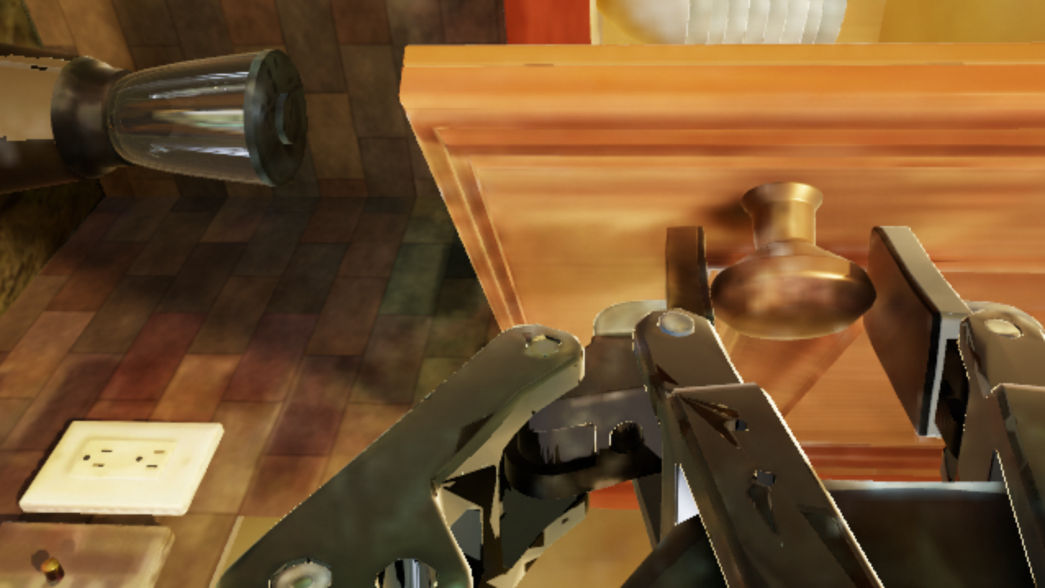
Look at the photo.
Give your best guess for how wide the blender jug at (217, 112) is. Report lengths in inches. Answer: 3.5 inches.
